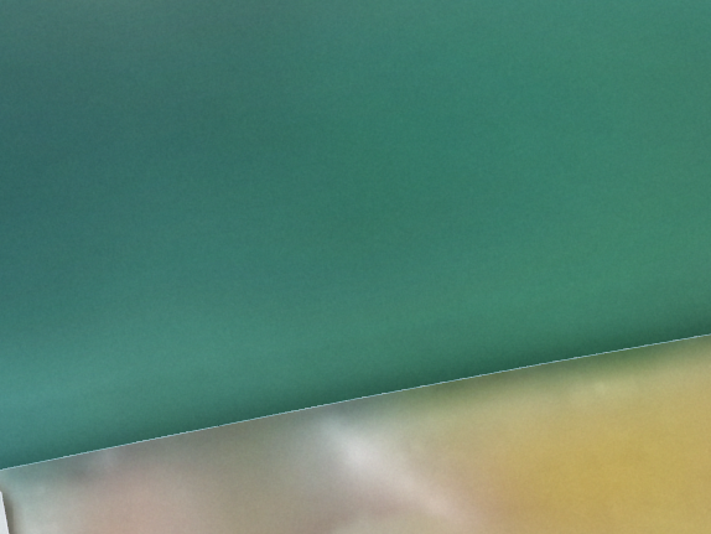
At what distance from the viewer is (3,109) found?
19.6 cm

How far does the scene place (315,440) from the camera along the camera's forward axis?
16.3cm

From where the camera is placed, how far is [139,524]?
6.35 inches

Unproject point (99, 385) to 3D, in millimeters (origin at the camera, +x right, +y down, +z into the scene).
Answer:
(-35, 16, 182)

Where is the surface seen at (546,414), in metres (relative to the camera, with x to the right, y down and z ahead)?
(0.023, 0.018, 0.162)

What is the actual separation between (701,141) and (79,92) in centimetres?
9.1

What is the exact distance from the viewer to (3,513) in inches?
6.36

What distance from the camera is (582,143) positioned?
0.618 feet

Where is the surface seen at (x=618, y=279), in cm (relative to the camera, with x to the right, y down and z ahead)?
(3.6, 0.2, 18.2)

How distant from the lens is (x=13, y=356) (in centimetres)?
18.4

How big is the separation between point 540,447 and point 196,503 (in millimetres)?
42

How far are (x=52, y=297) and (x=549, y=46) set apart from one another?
0.081 metres

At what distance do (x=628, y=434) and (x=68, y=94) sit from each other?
3.75 inches

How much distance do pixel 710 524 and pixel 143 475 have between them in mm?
68

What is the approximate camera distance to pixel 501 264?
0.184 m

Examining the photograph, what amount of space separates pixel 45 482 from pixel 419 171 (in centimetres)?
6.7

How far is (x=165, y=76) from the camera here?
0.196 m

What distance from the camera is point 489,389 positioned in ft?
0.537
